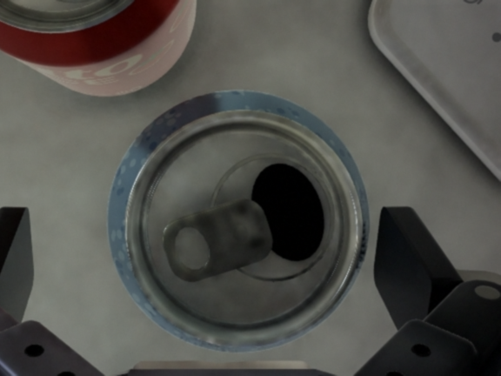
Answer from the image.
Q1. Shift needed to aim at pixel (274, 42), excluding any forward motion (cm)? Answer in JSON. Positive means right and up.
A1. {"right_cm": 3.1, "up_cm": 1.8}

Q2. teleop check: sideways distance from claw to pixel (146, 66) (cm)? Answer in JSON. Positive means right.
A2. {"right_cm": -1.6}

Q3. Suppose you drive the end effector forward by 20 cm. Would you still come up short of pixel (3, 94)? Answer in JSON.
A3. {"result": false}

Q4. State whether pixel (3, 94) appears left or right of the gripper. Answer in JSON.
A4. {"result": "left"}

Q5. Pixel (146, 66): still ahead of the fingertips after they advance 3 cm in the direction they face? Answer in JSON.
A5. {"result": true}

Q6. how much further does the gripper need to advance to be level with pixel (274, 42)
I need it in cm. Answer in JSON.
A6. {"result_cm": 10.7}

